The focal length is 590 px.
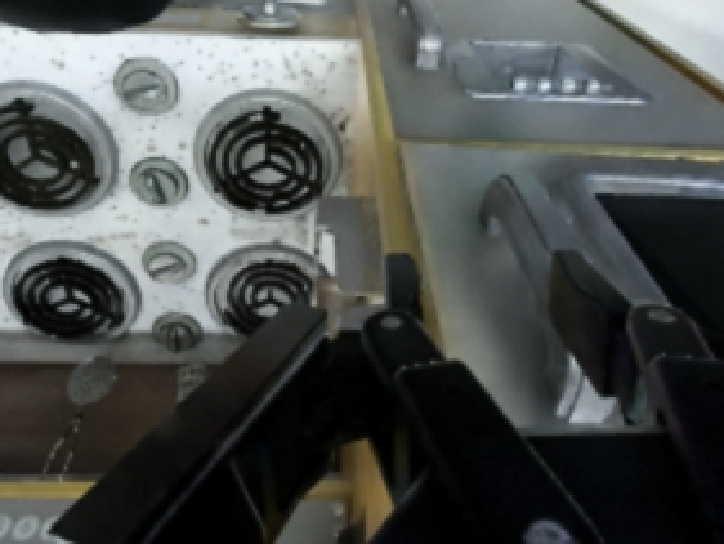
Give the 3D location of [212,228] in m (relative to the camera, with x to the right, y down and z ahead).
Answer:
(-0.146, -0.050, 0.578)

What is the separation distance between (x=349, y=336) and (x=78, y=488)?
0.36 metres

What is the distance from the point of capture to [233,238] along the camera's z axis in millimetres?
587

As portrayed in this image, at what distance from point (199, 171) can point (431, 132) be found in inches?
9.98

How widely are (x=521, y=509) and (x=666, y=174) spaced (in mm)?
270

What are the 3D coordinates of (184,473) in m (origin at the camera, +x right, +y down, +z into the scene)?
(-0.023, 0.024, 0.081)

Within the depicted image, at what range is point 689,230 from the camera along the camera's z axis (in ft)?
0.90

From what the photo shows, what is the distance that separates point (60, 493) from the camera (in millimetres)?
410

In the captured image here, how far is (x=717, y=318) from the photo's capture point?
0.760ft

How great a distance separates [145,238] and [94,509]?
0.54m

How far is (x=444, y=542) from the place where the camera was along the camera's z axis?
0.08 m

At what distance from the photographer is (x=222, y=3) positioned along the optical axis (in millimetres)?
535

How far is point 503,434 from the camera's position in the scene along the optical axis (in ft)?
0.28

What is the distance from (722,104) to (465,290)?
32.1 centimetres

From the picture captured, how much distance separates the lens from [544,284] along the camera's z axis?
0.635 feet

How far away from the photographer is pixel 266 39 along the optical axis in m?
0.46

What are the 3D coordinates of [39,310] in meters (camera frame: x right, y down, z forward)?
(-0.330, 0.031, 0.621)
